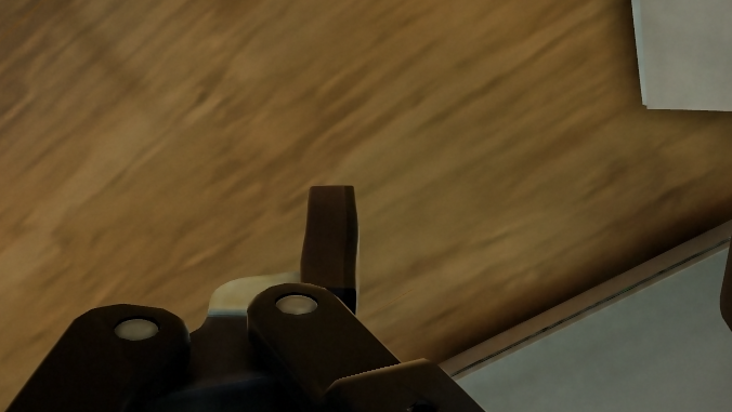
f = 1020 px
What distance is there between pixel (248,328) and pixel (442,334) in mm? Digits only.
184
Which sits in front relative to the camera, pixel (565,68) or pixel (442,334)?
pixel (565,68)
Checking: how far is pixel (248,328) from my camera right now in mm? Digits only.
119
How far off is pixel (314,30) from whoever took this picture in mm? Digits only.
247
